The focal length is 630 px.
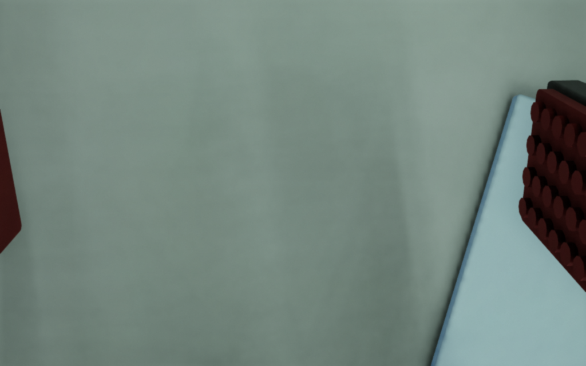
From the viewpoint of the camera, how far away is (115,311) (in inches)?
5.85

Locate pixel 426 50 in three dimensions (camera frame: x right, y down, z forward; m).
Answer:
(0.032, -0.032, 0.151)

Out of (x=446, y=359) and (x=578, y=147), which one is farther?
(x=446, y=359)

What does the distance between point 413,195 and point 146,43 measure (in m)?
0.073

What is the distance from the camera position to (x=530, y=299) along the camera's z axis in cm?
14.7

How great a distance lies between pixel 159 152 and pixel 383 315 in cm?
6.6

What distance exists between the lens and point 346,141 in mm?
150

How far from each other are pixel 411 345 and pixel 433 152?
0.046 meters

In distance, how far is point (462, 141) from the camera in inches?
5.94

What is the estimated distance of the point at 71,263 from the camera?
0.487 feet

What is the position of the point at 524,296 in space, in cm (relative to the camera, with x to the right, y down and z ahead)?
(5.4, 2.7, 14.7)

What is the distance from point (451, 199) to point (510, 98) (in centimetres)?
2.8

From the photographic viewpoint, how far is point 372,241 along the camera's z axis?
150 millimetres

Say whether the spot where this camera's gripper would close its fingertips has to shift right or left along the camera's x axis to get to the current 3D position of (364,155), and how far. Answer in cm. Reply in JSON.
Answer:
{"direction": "right", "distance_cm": 2.1}

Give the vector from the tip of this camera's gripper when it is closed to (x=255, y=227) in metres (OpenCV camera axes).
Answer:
(-0.005, 0.018, 0.042)

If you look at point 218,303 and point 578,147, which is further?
point 218,303

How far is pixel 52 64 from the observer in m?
0.149

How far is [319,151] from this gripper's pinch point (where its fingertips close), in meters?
0.044

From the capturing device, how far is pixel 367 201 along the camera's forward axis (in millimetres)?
150

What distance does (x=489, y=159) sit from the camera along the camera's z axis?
15.1 centimetres

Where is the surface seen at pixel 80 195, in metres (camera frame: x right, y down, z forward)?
(-0.050, 0.003, 0.149)

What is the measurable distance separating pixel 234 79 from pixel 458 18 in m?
0.056

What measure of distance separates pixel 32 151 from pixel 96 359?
5.1cm

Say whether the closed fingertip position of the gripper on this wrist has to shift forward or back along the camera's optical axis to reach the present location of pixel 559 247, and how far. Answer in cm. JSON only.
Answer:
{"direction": "back", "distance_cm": 2.1}
